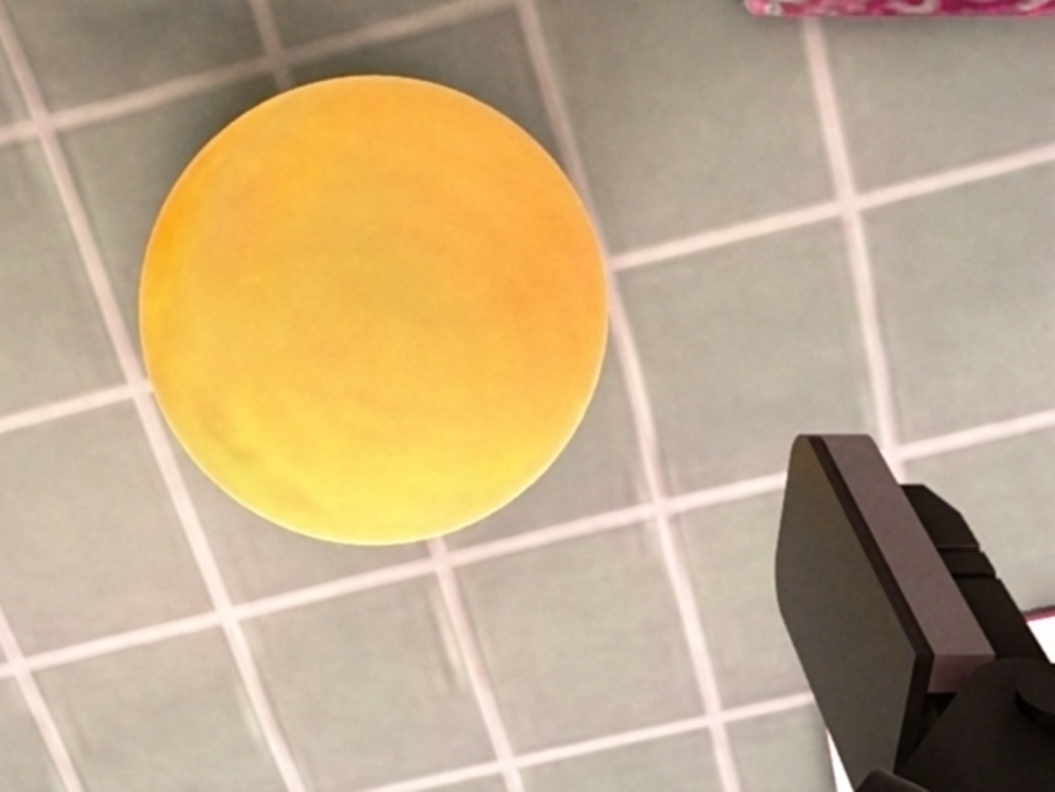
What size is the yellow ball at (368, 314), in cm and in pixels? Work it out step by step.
True size ≈ 5.9 cm
Endpoints: (208, 475), (539, 144)
Apparent size = √((539 − 208)² + (475 − 144)²) = 468 px
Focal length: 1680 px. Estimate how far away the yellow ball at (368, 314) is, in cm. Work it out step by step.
Distance from the camera = focal length × true size ÷ apparent size = 1680 × 5.9 ÷ 468 = 21.2 cm
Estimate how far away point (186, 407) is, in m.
0.211
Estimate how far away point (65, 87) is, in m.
0.250
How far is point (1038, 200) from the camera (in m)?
0.255
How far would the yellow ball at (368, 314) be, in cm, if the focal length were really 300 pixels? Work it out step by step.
Distance from the camera = focal length × true size ÷ apparent size = 300 × 5.9 ÷ 468 = 3.8 cm
